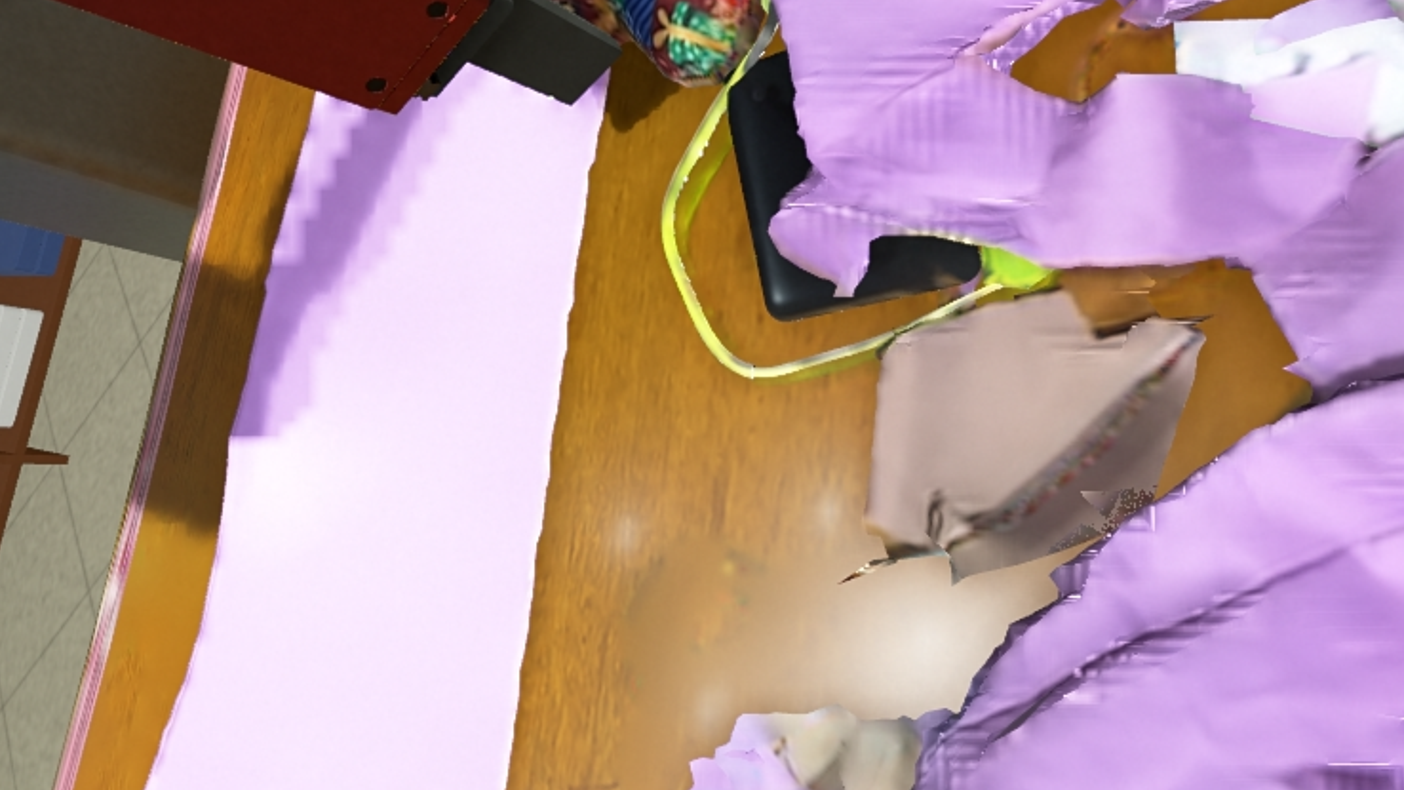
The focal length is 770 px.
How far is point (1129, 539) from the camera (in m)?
0.166
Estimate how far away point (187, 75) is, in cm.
54.6
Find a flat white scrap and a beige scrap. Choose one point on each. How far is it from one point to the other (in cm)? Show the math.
Flat white scrap: pixel (1355, 75), depth: about 18.6 cm
Beige scrap: pixel (1058, 446), depth: about 20.1 cm
Difference in the image plane: about 11.3 cm
Depth difference = 20.1 - 18.6 = 1.5 cm
Distance = sqrt(difference in the image plane^2 + depth difference^2) = sqrt(11.3^2 + 1.5^2) = 11.4 cm
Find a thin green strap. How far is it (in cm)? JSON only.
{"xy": [864, 345], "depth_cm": 22.6}
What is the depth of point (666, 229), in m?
0.263
